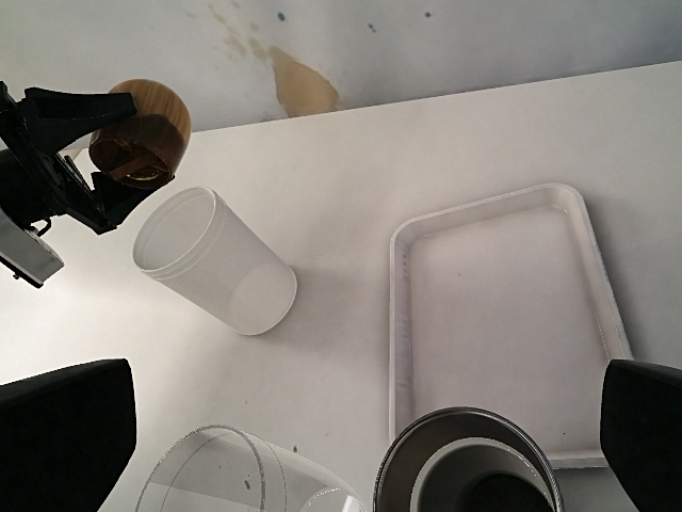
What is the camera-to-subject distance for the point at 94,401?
86 mm

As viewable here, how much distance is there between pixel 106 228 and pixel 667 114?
1.790 ft

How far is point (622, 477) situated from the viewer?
8.9cm

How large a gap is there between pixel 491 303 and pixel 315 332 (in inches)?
6.95

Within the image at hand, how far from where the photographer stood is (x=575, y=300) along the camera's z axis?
0.360m

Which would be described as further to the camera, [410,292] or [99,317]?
[99,317]

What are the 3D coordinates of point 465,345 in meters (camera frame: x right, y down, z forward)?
(0.104, 0.075, 0.384)

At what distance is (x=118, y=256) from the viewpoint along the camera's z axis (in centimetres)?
73.0

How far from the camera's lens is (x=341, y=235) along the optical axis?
1.732 feet

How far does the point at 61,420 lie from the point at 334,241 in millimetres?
454

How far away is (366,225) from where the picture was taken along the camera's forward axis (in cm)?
51.8

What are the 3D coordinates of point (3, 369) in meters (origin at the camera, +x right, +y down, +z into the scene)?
(-0.494, 0.167, 0.704)

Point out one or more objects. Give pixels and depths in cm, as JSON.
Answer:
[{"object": "plastic cup", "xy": [261, 292], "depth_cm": 46.5}, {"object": "wooden block", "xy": [131, 159], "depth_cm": 41.3}]

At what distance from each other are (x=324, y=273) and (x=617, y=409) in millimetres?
424

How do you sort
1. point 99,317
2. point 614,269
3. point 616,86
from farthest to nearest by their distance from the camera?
point 99,317 > point 616,86 > point 614,269

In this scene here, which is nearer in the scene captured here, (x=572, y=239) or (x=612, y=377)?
(x=612, y=377)

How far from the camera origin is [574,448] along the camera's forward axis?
30.7 cm

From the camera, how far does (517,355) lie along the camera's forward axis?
1.176 ft
